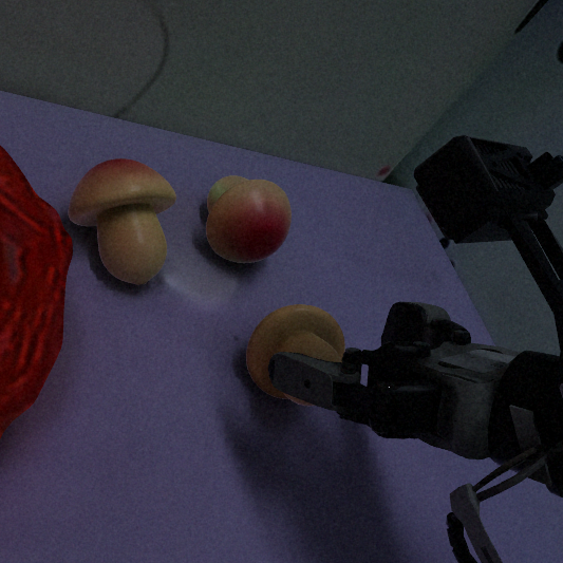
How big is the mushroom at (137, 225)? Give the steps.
Real size ≈ 7.1 cm
Edge pixels: (94, 166), (164, 262)
Apparent size = √((164 - 94)² + (262 - 166)²) = 119 px
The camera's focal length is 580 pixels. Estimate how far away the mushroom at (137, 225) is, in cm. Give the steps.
Depth = focal length · real size / apparent size = 580 · 7.1 / 119 = 34.6 cm
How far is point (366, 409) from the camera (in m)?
0.27
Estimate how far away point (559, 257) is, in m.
0.25
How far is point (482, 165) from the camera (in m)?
0.23
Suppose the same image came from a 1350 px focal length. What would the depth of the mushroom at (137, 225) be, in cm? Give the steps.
Depth = focal length · real size / apparent size = 1350 · 7.1 / 119 = 80.5 cm
